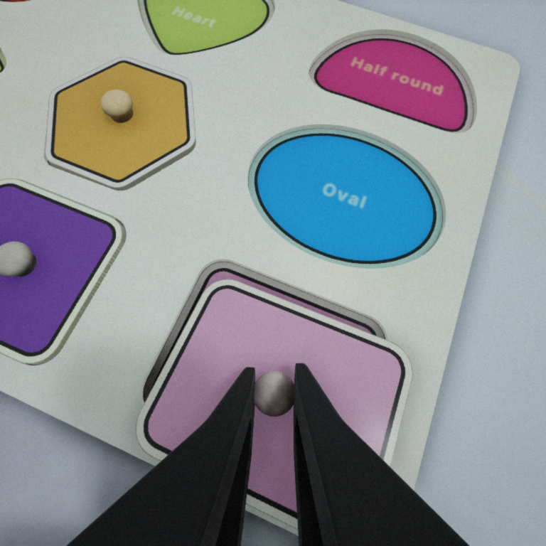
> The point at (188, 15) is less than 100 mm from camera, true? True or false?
false
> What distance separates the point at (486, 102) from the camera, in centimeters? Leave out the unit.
16.7
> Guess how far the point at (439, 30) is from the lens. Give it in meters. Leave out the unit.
0.189
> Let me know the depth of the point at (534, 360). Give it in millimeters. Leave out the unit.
135
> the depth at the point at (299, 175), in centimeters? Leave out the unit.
15.5
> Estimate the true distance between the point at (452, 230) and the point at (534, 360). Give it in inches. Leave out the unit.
2.3
